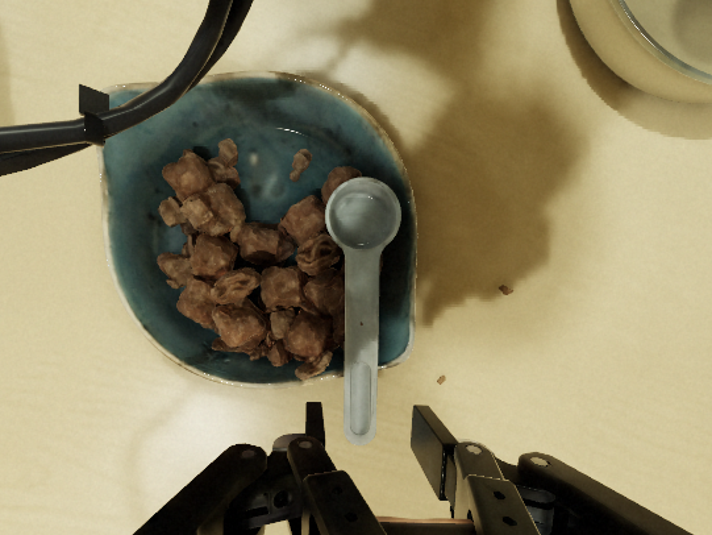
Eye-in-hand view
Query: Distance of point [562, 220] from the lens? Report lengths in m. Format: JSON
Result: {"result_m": 0.261}
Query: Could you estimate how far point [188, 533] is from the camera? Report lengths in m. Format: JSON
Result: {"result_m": 0.064}
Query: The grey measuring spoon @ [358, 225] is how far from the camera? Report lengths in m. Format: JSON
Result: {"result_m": 0.207}
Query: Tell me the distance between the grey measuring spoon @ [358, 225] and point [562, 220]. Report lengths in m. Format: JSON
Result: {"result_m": 0.151}
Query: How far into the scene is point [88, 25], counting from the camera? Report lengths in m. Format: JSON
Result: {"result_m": 0.214}
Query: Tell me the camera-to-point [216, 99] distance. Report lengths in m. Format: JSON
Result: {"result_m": 0.199}
